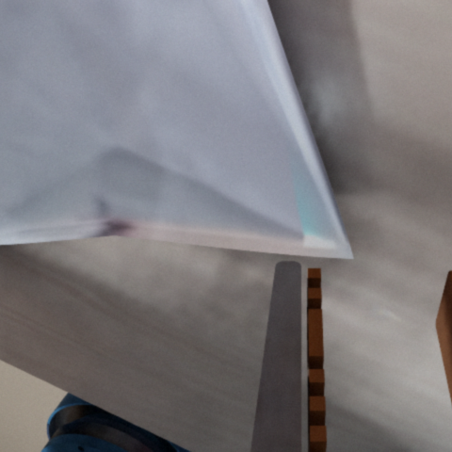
(1) Sighting down the gripper, is the point at (178, 56) within 3 cm of that line?
Solution: No.
(2) I'd like the distance from the camera to the point at (121, 318).
Solution: 31.0 cm.
(3) I'd like the distance from the camera to the point at (56, 127).
Solution: 24.5 cm.
(4) Do we move right or left to line up with the point at (121, 318)?
Solution: Left.
(5) Could you work out how far sideways the hand needs to shift to line up with the point at (56, 127)?
Solution: Left 11.5 cm.
